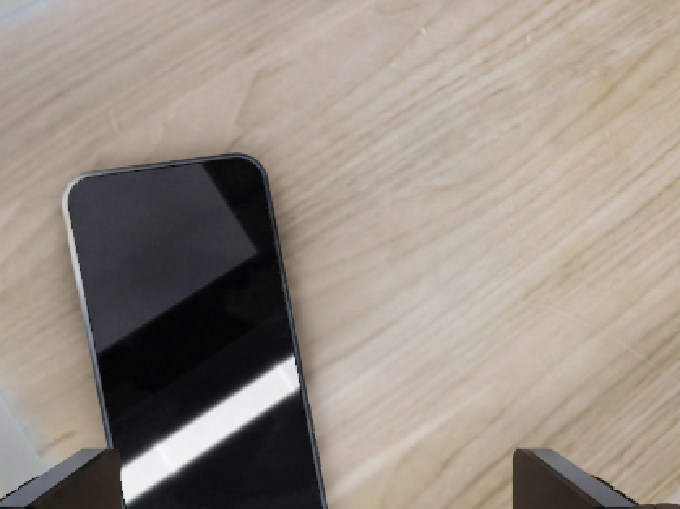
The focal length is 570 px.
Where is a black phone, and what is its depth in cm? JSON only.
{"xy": [182, 422], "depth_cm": 21.9}
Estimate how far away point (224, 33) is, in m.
0.24
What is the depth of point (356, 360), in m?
0.25
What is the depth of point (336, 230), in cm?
24.8
